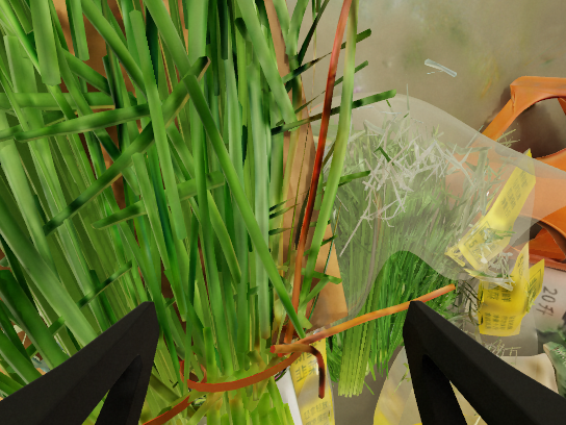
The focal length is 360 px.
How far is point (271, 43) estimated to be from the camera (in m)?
0.214

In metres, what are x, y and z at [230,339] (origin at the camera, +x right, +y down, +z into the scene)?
(-0.036, 0.086, 0.242)

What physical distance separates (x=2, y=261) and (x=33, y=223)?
3.4cm

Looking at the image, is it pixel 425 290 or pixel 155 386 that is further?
pixel 425 290

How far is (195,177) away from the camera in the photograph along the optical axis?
166 millimetres

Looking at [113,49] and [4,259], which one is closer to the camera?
[113,49]

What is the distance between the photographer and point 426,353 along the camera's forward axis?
0.314ft

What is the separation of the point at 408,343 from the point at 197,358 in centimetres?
16.6

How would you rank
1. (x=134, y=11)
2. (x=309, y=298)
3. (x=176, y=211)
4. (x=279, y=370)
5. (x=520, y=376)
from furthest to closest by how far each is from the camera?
(x=309, y=298) > (x=279, y=370) > (x=176, y=211) > (x=134, y=11) > (x=520, y=376)

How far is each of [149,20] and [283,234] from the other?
0.506 ft

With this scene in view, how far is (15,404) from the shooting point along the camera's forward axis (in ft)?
0.201

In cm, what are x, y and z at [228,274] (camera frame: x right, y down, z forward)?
(-3.1, 3.5, 20.0)

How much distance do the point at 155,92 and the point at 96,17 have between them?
3.5cm

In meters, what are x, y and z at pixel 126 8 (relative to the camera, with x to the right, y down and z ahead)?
(-0.065, -0.084, 0.145)

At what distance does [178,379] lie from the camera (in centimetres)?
23.4

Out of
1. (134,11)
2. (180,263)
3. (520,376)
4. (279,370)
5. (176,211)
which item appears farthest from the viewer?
(279,370)

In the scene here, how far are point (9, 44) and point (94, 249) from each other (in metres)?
0.103

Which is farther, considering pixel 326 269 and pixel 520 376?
pixel 326 269

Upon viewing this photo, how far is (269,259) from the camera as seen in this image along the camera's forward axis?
0.591ft

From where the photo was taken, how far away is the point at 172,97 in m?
0.145

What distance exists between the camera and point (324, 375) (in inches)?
10.03

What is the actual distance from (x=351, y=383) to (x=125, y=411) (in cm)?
49.2

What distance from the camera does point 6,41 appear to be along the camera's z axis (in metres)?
0.142
